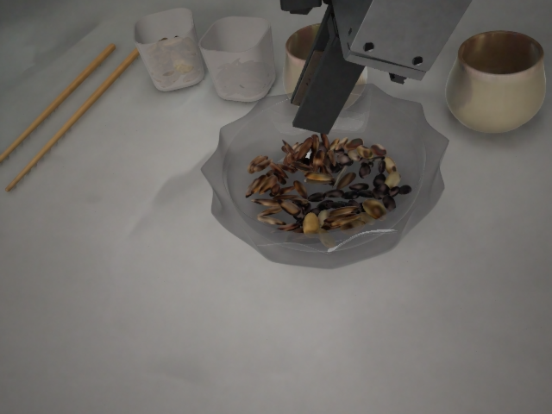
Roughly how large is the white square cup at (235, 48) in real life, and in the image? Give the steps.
True span: about 8.7 cm
Edge pixels: (232, 15), (241, 100)
Span in the image = sqrt((241 - 232)^2 + (100 - 15)^2) = 85 px
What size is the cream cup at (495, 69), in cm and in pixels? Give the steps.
True span: about 8.8 cm
Edge pixels: (495, 31), (495, 132)
Span in the image = 132 - 31 = 101 px
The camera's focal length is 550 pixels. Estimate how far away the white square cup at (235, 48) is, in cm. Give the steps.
Depth = focal length * true span / span in the image = 550 * 8.7 / 85 = 56.3 cm
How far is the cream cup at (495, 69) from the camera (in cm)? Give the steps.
Depth = focal length * true span / span in the image = 550 * 8.8 / 101 = 47.9 cm
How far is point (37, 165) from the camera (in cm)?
54.8
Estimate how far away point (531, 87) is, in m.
0.440
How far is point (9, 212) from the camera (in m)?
0.507
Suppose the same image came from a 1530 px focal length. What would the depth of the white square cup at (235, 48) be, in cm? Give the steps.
Depth = focal length * true span / span in the image = 1530 * 8.7 / 85 = 156.6 cm
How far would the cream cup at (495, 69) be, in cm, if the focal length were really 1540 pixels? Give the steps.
Depth = focal length * true span / span in the image = 1540 * 8.8 / 101 = 134.2 cm
